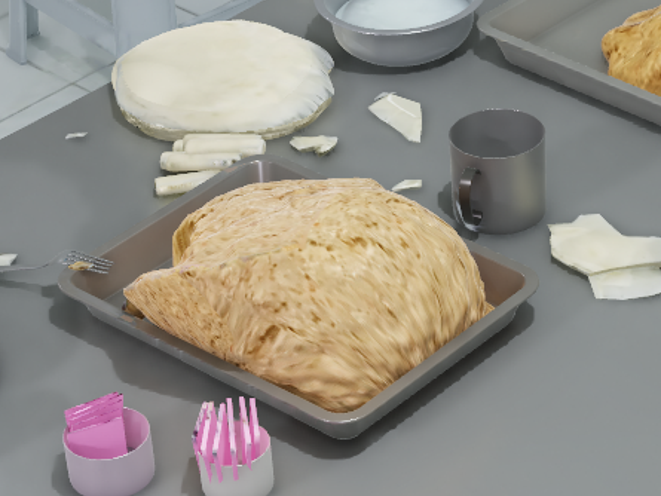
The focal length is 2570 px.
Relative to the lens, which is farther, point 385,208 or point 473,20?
point 473,20

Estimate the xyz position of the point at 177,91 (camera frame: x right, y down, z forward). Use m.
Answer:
(-0.160, -0.164, 2.687)

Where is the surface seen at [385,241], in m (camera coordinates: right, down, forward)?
(0.048, -0.006, 2.247)

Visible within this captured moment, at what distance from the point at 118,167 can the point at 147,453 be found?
0.524 m

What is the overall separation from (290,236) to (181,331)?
0.146 m

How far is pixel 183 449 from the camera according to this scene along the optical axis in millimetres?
2239

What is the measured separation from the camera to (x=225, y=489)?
2156 mm

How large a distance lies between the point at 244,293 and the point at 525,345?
0.937 feet

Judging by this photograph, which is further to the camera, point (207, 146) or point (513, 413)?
point (207, 146)

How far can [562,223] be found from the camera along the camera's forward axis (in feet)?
8.174

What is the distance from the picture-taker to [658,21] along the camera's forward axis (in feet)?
8.822

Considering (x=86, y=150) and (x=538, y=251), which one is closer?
(x=538, y=251)

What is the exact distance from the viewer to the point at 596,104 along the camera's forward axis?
2.671 metres

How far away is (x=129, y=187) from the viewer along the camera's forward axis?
8.539ft

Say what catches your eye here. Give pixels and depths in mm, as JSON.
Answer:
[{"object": "steel tray", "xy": [572, 55], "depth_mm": 2755}]

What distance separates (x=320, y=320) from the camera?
2210mm

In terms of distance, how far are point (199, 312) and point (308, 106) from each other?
484 mm

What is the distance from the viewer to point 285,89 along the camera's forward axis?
105.34 inches
